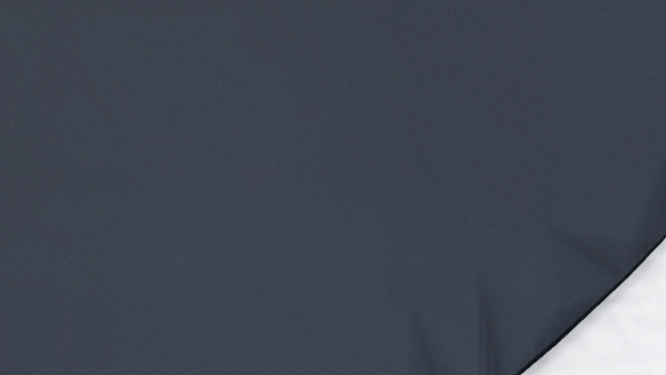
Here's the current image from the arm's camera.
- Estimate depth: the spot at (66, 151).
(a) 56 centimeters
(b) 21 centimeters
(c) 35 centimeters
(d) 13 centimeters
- b
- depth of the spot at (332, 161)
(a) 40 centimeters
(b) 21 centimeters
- b
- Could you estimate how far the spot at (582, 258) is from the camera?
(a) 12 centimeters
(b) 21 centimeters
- b
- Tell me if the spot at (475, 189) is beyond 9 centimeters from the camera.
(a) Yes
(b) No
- a
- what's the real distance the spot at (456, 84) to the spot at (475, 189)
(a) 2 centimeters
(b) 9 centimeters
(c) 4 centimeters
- a
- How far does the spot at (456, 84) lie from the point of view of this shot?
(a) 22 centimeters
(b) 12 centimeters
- a
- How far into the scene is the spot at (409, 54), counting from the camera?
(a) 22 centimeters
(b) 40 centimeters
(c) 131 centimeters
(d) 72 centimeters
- a
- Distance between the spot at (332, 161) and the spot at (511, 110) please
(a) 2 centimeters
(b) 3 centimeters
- b
